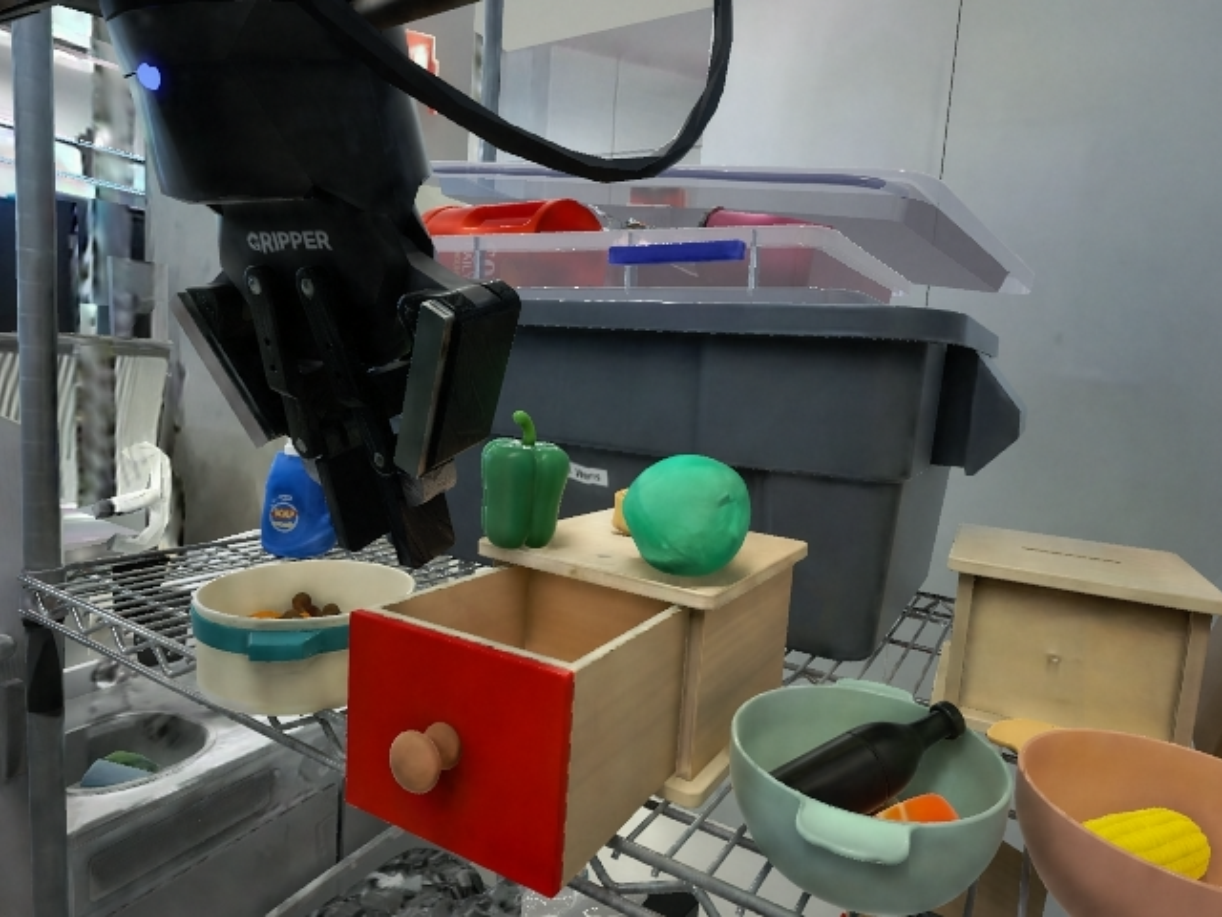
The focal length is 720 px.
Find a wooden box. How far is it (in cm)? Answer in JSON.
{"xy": [445, 723], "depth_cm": 28.9}
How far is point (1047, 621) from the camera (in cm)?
44.7
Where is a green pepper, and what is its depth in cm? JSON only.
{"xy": [506, 463], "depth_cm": 37.5}
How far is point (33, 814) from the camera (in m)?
0.62
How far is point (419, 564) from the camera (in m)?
0.26
